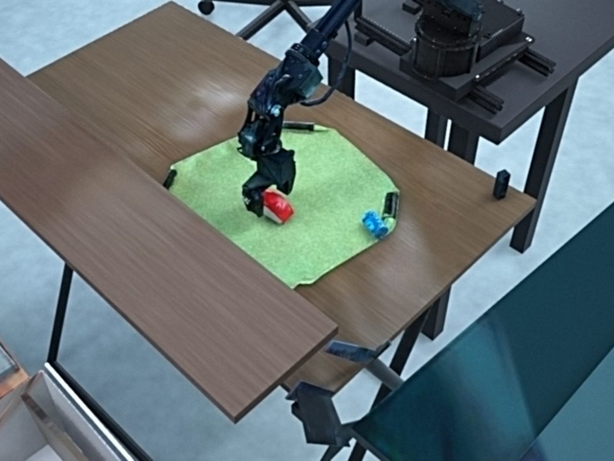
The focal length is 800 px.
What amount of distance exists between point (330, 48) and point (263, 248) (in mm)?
550

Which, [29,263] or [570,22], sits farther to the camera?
[29,263]

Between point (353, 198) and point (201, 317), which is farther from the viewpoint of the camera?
point (353, 198)

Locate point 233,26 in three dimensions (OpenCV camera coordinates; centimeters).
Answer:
(-25.8, -71.1, 279.7)

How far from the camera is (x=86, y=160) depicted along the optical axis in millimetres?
1048

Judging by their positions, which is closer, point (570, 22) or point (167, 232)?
point (167, 232)

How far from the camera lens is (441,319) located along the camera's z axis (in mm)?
1856

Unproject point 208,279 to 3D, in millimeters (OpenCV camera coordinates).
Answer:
(-111, 56, 909)

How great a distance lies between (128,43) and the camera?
1.448 m

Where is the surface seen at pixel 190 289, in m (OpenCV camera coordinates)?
(-0.130, 0.066, 0.899)

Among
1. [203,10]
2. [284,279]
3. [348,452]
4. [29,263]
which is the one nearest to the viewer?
[284,279]

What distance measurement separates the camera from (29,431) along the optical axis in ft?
3.717

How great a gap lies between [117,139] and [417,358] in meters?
0.922

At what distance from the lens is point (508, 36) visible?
4.447 feet

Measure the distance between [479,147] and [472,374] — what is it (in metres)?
1.487

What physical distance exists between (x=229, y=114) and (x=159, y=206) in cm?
36.0

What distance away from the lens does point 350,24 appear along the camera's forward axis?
1515 millimetres

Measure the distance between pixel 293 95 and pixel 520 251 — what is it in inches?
47.83

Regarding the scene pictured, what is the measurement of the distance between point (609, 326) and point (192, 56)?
0.830m

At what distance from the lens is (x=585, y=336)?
987 millimetres

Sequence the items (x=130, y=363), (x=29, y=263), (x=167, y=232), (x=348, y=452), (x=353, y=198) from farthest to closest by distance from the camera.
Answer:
(x=29, y=263)
(x=130, y=363)
(x=348, y=452)
(x=353, y=198)
(x=167, y=232)

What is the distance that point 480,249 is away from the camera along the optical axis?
1.101m

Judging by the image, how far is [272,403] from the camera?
1.784 meters
